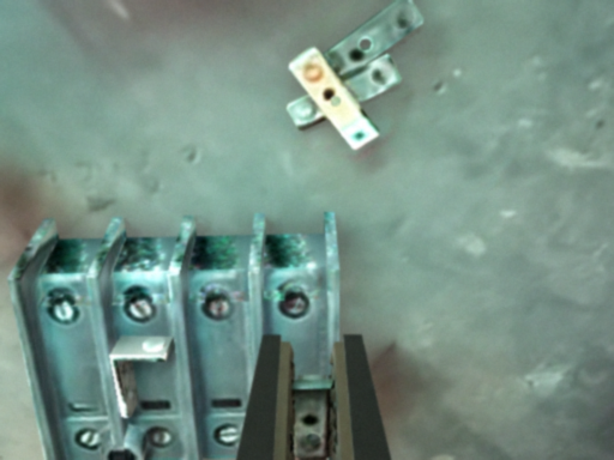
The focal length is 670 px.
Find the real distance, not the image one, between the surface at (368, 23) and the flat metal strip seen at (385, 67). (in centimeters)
Roughly 1.2 centimeters.
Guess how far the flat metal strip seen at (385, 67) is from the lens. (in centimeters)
Roughly 16.7 centimeters.
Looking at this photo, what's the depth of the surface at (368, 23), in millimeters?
Roughly 162 millimeters.
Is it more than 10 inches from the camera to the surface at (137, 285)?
No.
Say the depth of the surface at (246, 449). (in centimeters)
Roughly 11.3 centimeters.
